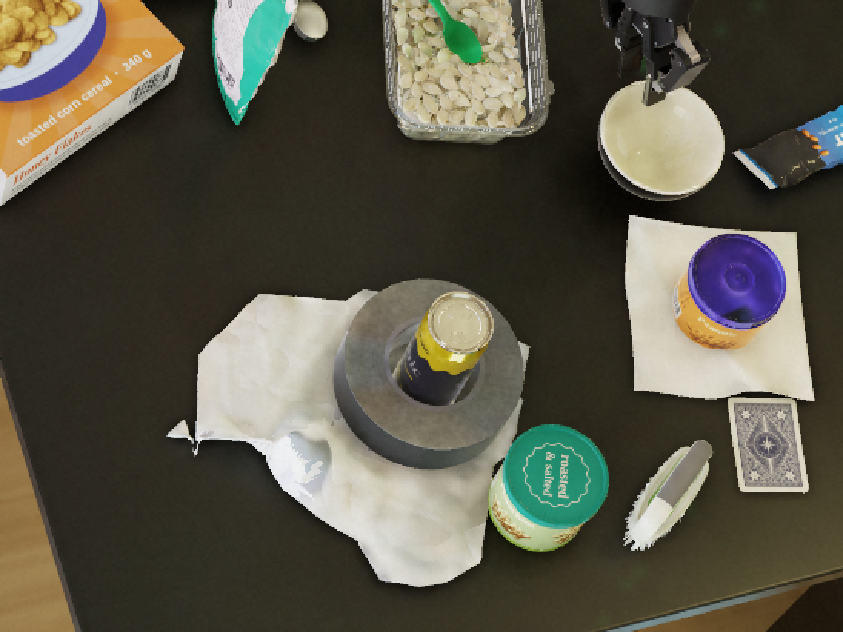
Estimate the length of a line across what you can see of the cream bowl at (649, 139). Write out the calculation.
Physical size ≈ 11.5 cm
Edge pixels: (598, 131), (722, 154)
Size in pixels = √((722 − 598)² + (154 − 131)²) = 126 px
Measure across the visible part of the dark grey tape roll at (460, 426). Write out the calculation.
Physical size ≈ 15.4 cm
Edge pixels: (346, 333), (510, 415)
Size in pixels = √((510 − 346)² + (415 − 333)²) = 183 px
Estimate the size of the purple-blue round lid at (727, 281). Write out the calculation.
Physical size ≈ 8.8 cm
Edge pixels: (688, 281), (786, 281)
Size in pixels = 786 − 688 = 98 px
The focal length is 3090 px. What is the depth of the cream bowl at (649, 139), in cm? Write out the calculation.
Depth = focal length × physical size / size in pixels = 3090 × 11.5 / 126 = 282.0 cm
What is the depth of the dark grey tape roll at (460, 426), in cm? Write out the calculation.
Depth = focal length × physical size / size in pixels = 3090 × 15.4 / 183 = 260.0 cm
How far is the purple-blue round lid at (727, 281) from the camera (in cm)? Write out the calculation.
Depth = focal length × physical size / size in pixels = 3090 × 8.8 / 98 = 277.5 cm
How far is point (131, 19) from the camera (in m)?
2.657
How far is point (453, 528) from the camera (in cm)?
257.3
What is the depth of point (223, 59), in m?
2.676
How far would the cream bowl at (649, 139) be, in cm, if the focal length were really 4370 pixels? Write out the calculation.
Depth = focal length × physical size / size in pixels = 4370 × 11.5 / 126 = 398.8 cm
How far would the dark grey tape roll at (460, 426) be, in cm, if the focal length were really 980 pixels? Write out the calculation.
Depth = focal length × physical size / size in pixels = 980 × 15.4 / 183 = 82.5 cm
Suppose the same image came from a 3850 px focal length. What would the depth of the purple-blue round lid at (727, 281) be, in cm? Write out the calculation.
Depth = focal length × physical size / size in pixels = 3850 × 8.8 / 98 = 345.7 cm
